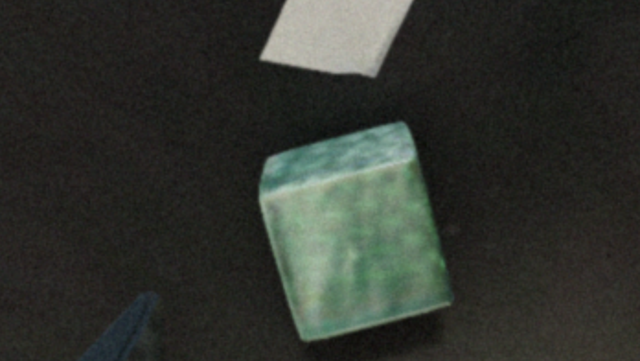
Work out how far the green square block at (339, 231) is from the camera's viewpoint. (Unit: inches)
7.9
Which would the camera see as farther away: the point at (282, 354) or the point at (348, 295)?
point at (282, 354)
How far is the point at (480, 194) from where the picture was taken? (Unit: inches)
9.0
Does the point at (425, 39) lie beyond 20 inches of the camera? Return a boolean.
false
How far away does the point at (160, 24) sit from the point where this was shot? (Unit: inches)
8.7
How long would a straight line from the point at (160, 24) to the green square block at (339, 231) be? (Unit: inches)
2.2
